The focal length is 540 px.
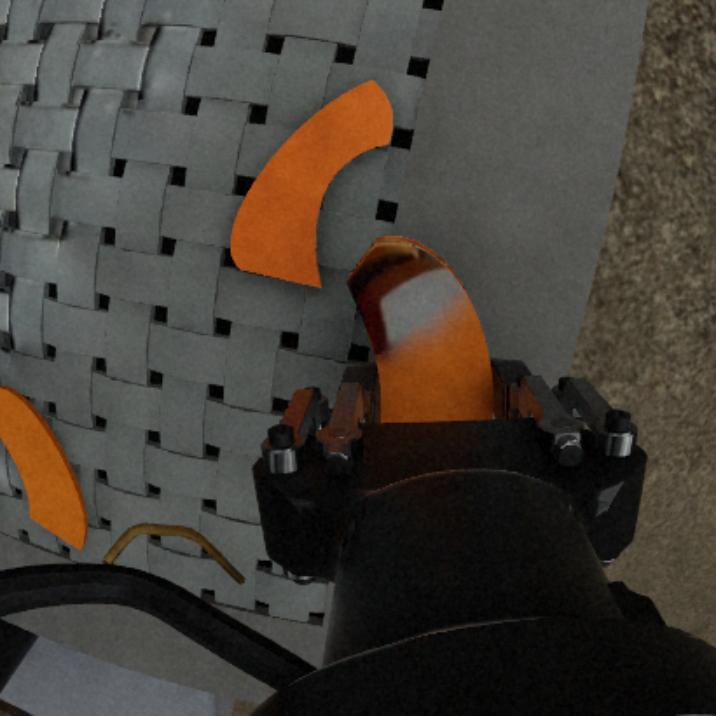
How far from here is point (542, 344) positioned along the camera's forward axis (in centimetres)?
24.5

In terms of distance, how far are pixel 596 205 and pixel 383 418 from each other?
0.138 meters

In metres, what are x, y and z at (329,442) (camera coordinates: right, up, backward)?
(-0.007, -0.019, -0.121)

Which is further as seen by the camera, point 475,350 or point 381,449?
point 475,350

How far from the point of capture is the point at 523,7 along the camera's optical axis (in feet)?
0.657

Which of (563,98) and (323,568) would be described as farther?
(563,98)

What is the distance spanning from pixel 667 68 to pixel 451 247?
52.4 centimetres

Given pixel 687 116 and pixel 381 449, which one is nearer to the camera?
pixel 381 449

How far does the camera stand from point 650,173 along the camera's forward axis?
55.5cm

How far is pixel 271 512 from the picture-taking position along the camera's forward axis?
4.67 inches

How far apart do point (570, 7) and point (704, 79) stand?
49.1 cm

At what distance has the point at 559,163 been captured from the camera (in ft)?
0.722

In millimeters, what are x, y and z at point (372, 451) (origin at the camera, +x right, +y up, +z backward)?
(3, -22, -129)

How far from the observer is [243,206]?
9.12 inches

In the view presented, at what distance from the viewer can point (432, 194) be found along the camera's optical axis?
229 mm

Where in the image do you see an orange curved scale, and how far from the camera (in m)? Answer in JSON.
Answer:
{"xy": [419, 311], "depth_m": 0.182}

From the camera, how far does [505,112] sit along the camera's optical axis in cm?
21.6

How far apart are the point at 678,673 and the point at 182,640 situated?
353 mm
